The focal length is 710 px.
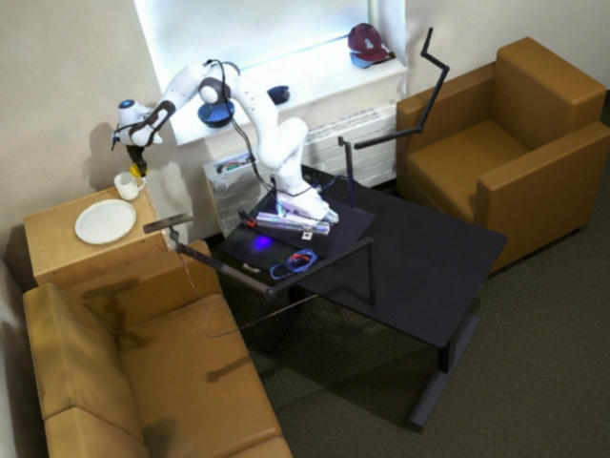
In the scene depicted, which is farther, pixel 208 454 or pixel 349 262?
pixel 349 262

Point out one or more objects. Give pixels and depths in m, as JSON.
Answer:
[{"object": "white plate", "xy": [111, 213], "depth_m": 3.128}, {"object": "white mug", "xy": [124, 186], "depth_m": 3.109}, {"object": "maroon baseball cap", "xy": [365, 43], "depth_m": 3.580}]

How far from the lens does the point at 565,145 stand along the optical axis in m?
3.198

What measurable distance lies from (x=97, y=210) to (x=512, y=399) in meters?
2.023

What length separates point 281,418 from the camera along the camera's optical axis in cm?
319.6

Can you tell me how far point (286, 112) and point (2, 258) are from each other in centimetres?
154.0

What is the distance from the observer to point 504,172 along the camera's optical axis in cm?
312.1

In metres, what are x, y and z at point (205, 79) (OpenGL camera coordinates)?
(-0.361, 0.541, -2.569)

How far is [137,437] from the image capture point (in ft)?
8.592

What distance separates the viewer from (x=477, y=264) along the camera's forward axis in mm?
2708

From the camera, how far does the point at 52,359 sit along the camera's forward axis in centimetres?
245.6

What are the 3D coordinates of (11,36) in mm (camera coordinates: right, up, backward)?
(-1137, 745, -2747)

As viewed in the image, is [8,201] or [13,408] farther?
[8,201]

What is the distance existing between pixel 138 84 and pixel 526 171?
68.50 inches

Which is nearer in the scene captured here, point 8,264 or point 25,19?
point 25,19

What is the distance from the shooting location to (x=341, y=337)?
11.308 ft

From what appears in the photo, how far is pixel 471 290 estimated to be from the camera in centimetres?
262.6

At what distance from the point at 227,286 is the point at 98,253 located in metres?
0.911
